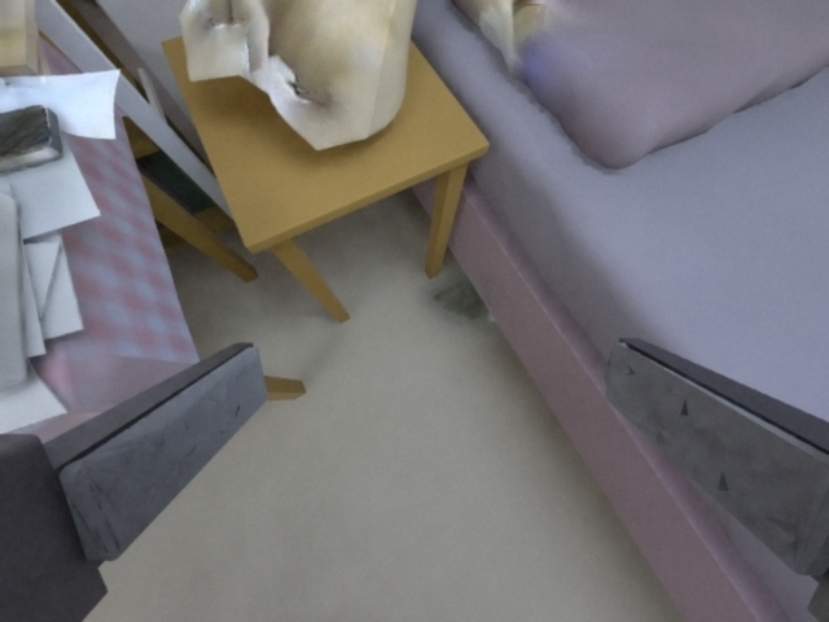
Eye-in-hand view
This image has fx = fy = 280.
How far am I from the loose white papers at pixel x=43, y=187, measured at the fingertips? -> Approx. 43.4 centimetres
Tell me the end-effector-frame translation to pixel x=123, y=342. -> 32.6 centimetres to the left, then 8.1 centimetres down, then 21.1 centimetres forward
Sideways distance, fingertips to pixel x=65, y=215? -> 33.7 centimetres to the left
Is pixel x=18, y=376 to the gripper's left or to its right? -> Left
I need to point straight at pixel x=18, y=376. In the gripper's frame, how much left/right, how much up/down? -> 30.6 centimetres to the left, then 7.0 centimetres down
